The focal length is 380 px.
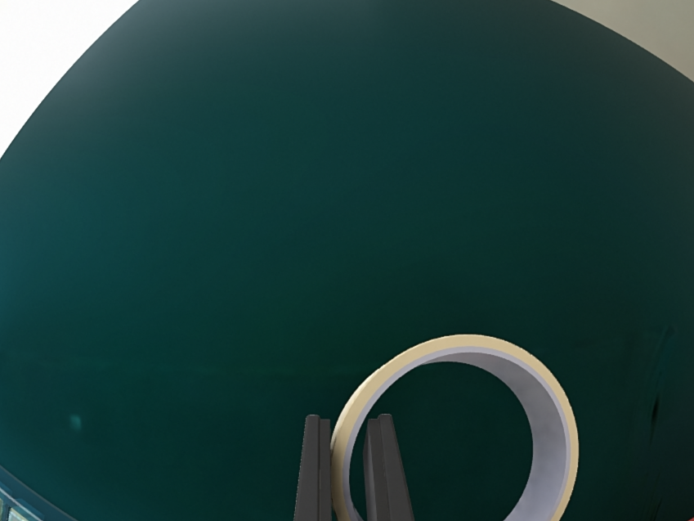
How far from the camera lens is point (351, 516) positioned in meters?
0.097

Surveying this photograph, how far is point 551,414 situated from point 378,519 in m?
0.075

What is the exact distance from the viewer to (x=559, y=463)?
0.109 m

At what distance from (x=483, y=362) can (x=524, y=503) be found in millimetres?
60

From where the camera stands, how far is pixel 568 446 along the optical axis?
107 millimetres

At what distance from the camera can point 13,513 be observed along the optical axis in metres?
0.127

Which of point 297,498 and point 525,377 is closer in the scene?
point 297,498

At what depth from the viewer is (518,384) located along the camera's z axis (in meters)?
0.130

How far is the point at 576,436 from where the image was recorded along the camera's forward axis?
10.8cm

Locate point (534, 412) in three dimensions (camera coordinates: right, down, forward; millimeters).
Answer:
(73, 57, 128)

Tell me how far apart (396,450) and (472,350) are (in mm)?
41

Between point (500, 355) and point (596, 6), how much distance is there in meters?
1.056

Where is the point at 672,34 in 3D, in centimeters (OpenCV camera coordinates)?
(84.6, -58.4, 61.4)

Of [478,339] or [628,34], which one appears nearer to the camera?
[478,339]

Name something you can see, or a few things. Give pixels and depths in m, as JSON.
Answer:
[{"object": "masking tape roll", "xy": [548, 463], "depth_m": 0.115}]

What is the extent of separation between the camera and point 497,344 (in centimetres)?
12.0

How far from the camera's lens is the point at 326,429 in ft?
0.344

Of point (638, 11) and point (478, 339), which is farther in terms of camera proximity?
point (638, 11)
